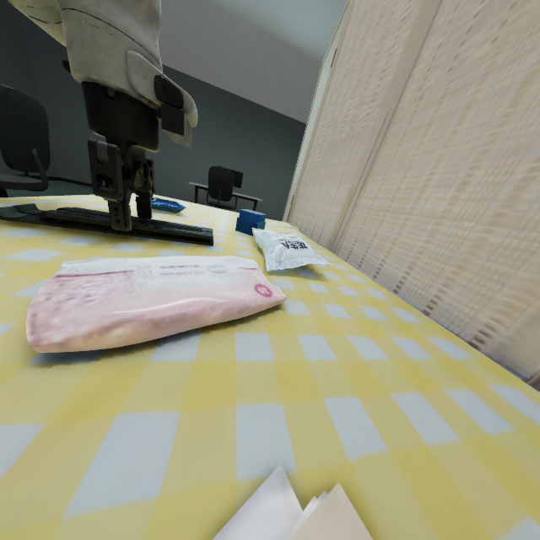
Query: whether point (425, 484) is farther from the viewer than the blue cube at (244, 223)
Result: No
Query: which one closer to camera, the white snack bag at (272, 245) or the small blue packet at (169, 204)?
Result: The white snack bag
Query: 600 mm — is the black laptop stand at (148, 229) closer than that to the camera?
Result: Yes
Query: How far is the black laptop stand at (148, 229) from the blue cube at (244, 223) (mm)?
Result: Approximately 231 mm
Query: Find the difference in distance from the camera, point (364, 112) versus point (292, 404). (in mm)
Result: Approximately 437 mm
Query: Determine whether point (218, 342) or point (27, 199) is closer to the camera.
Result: Point (218, 342)
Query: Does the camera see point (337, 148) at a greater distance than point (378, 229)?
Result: Yes
